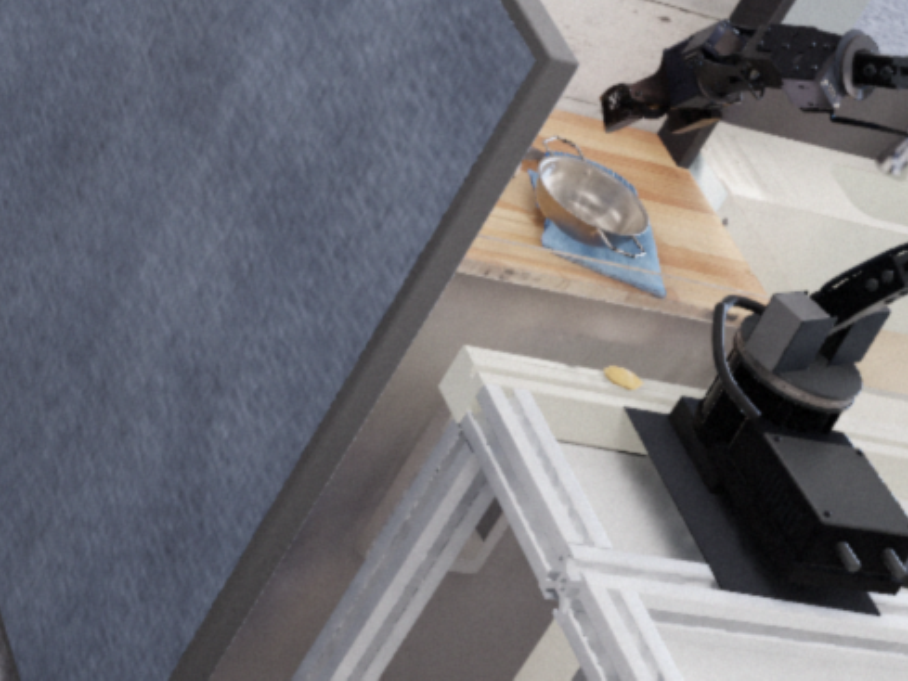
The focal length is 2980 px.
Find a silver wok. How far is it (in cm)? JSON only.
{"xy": [593, 195], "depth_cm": 235.7}
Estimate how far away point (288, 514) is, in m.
2.084
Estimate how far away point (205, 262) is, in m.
2.247
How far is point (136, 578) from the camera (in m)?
2.242
